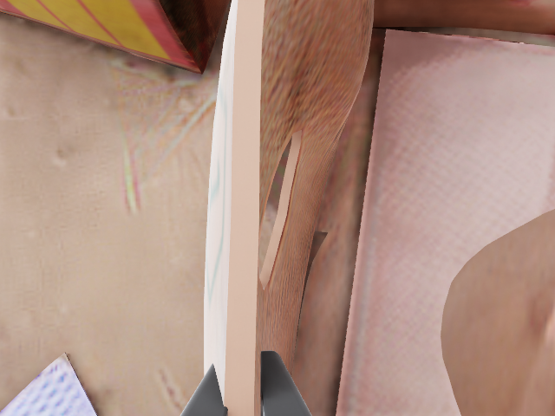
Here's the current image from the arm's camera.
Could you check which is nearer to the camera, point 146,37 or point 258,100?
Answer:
point 258,100
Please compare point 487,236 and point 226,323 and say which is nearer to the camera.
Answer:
point 226,323
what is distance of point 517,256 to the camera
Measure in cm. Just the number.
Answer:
31.3
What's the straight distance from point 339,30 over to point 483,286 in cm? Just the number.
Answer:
16.9
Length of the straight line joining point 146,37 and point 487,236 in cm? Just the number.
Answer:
23.2
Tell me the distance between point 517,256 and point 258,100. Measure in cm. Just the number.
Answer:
26.4
